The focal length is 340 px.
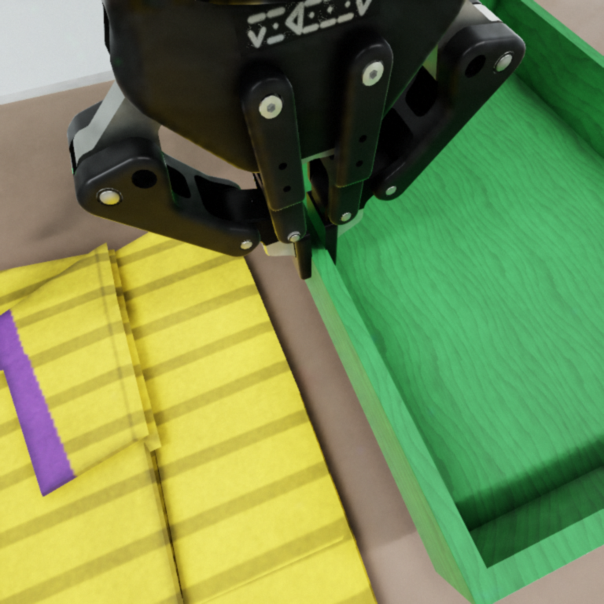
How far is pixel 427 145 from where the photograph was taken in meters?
0.115

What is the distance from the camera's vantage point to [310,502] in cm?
16.5

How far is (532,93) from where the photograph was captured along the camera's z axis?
0.247 meters

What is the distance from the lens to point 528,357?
0.552 ft

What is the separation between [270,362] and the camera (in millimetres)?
193

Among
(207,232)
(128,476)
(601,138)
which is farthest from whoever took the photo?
(601,138)

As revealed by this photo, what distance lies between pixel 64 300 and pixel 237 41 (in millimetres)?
190

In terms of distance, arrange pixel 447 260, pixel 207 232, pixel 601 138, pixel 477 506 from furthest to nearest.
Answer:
pixel 601 138
pixel 447 260
pixel 477 506
pixel 207 232

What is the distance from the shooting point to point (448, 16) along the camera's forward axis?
8.2 centimetres

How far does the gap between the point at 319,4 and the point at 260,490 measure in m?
0.182

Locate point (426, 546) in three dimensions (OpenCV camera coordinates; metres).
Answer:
(0.050, 0.098, 0.138)

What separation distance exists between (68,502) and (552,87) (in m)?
0.377

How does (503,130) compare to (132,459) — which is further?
(503,130)

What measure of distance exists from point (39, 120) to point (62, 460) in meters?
0.283

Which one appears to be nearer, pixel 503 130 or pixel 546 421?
pixel 546 421

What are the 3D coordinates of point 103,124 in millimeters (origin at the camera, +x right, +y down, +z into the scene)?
(-48, -42, 83)

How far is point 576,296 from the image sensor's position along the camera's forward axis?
18.1 cm

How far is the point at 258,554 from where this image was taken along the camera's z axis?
0.516ft

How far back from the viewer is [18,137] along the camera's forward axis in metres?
0.286

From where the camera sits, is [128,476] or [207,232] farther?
[128,476]

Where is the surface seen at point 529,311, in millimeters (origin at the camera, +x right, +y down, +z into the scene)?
(118, 5, 178)

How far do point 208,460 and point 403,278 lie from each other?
13.9 centimetres

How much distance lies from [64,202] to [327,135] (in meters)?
0.243
